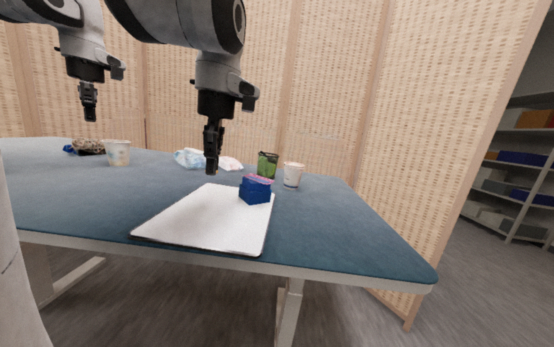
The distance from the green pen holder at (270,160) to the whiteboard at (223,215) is 366 millimeters.
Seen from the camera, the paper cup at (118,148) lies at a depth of 598 millimeters.
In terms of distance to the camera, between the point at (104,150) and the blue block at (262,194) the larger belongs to the point at (104,150).
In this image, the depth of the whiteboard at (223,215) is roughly 390 millimeters.
